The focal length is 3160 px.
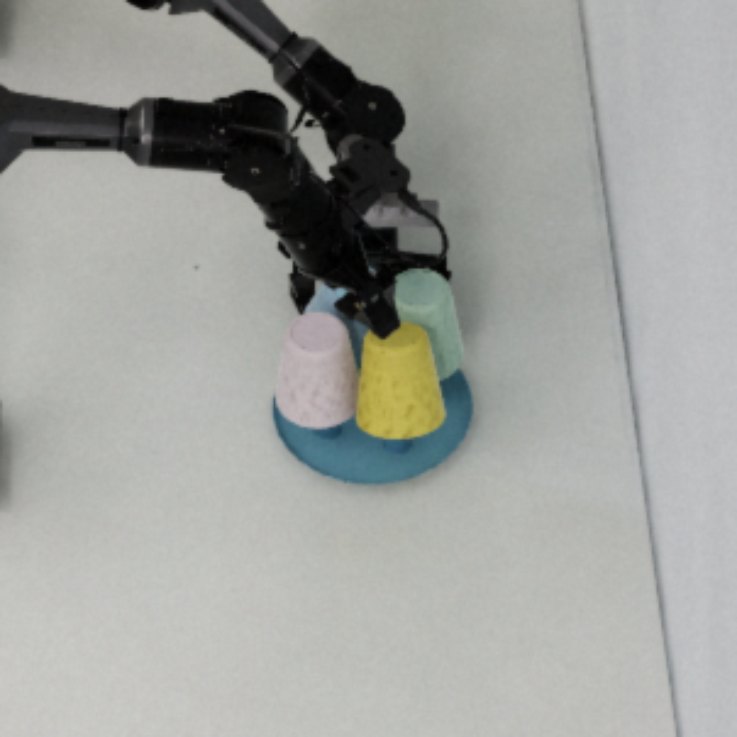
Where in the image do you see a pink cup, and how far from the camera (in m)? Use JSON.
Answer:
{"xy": [318, 355], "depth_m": 2.790}

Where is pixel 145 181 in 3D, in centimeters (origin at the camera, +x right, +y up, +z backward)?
(-22.1, 18.5, -312.4)

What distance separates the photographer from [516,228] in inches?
121.08

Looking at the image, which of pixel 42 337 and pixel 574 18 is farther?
pixel 574 18

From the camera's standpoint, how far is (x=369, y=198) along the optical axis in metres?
2.659

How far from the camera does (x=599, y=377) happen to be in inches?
116.11

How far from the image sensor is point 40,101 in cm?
256.1

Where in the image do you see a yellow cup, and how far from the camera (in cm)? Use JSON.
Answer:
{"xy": [396, 374], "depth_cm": 278.8}

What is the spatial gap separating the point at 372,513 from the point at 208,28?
2.172 ft

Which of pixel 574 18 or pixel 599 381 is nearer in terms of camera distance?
pixel 599 381

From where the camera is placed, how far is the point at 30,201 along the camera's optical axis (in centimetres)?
310.8

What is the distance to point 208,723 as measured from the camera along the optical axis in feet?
8.855

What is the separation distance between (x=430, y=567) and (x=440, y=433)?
6.00 inches

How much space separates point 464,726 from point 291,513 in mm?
278

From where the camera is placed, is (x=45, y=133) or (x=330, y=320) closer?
(x=45, y=133)

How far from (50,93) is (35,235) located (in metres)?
0.197

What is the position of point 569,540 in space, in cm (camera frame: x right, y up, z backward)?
(18.0, -15.4, -282.4)

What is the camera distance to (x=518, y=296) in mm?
3017

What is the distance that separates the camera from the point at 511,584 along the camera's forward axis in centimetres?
279.3
